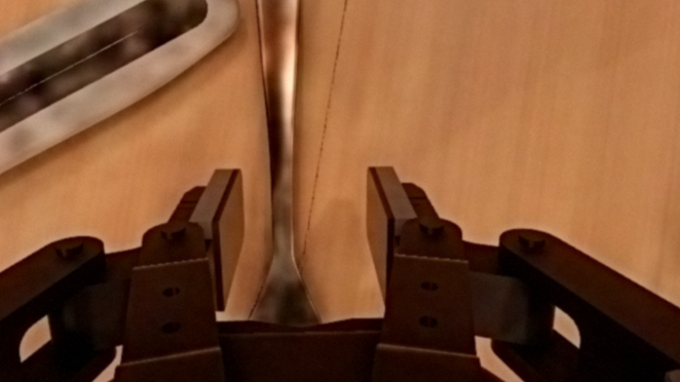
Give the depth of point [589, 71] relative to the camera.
around 7.4 inches
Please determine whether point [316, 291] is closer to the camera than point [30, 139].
no
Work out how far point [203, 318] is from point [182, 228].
around 1.5 inches
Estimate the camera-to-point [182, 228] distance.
around 4.4 inches
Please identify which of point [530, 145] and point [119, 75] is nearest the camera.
point [119, 75]
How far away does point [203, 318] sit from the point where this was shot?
around 3.1 inches
